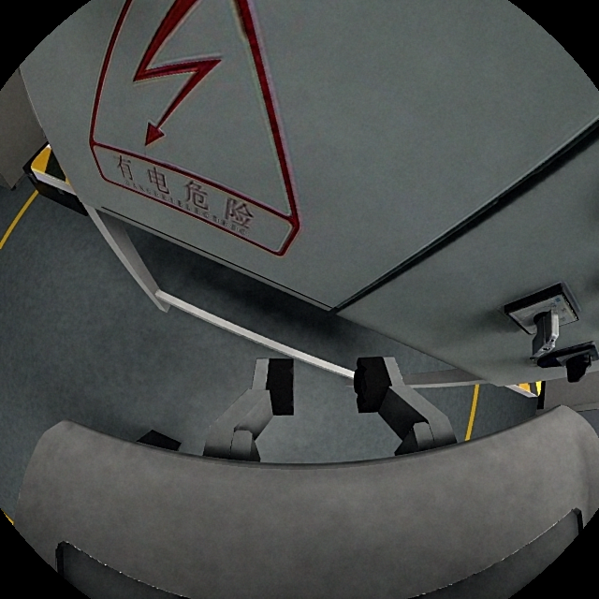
The camera sees point (x=433, y=122) at a depth of six centimetres.
From the viewpoint of this photo, point (x=226, y=128) is nine centimetres away.
The depth of point (x=287, y=408) is nine centimetres.
